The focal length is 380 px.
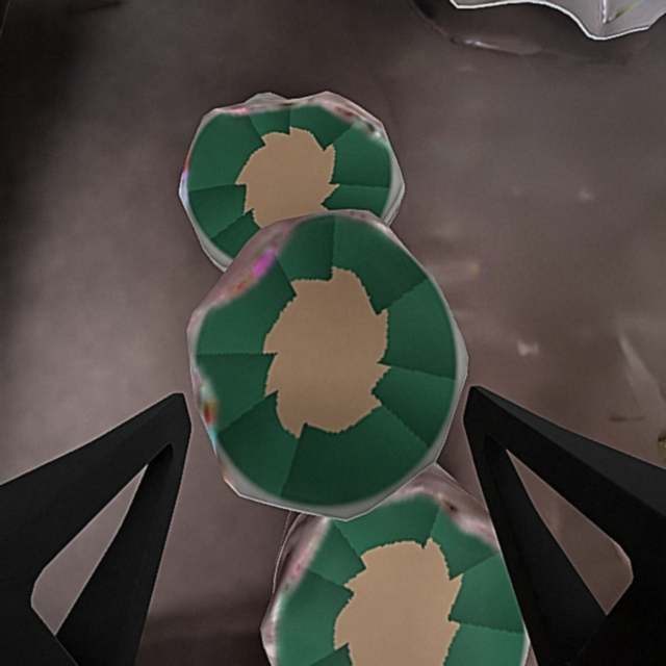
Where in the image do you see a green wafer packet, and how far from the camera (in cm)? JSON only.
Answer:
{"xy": [332, 396], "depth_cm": 11.2}

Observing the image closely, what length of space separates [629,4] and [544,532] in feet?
0.996

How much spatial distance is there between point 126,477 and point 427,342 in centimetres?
8.4

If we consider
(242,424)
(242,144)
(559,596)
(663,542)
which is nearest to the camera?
(663,542)

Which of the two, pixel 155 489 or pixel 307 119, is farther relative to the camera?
pixel 307 119

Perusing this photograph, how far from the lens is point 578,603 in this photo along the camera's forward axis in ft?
0.276

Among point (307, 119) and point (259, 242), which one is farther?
point (307, 119)

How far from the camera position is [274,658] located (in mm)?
134

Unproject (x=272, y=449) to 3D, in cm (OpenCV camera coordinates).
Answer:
(-1.7, 3.3, 10.8)

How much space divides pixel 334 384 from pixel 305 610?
8.7cm

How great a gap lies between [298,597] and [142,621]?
6.6cm

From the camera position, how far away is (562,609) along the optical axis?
83mm

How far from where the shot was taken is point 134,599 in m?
0.084

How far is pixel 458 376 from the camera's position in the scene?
0.370 ft

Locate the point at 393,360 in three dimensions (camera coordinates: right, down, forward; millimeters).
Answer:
(18, 8, 115)

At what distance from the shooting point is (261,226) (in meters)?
0.161

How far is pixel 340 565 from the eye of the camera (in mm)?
140

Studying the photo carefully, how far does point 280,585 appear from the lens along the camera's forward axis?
140mm
